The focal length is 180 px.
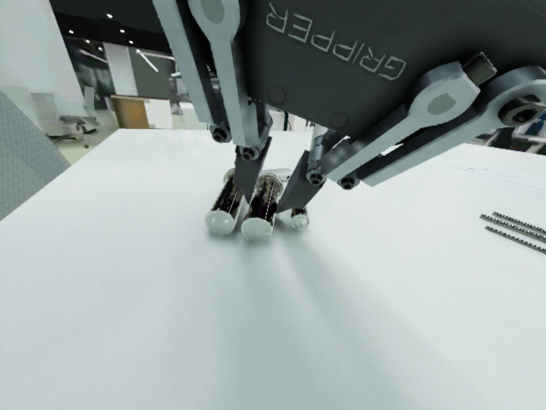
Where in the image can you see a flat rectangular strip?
(464, 167)

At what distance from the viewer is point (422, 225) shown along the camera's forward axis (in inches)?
6.01

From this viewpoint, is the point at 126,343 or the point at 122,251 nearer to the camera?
the point at 126,343

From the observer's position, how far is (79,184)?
0.17 meters

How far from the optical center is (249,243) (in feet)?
0.39

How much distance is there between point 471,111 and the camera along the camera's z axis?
0.139ft

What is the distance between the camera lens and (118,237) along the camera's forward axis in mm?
114

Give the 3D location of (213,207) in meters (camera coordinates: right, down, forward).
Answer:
(-0.037, 0.002, 0.116)

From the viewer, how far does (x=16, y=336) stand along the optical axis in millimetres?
66

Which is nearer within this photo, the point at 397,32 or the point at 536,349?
the point at 397,32

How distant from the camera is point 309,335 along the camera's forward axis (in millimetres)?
73

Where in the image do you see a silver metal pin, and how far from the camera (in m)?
(264,214), 0.113 m

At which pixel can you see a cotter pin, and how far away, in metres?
[495, 220], 0.163 metres

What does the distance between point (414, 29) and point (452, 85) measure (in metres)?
0.01

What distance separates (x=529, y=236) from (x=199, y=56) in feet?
0.84

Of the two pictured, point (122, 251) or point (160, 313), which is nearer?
point (160, 313)

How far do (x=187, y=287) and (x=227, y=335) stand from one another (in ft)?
0.10

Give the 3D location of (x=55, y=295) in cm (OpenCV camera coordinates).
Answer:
(-9.4, 3.9, 8.0)

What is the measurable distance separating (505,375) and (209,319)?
11.1 cm

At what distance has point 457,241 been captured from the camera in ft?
0.45
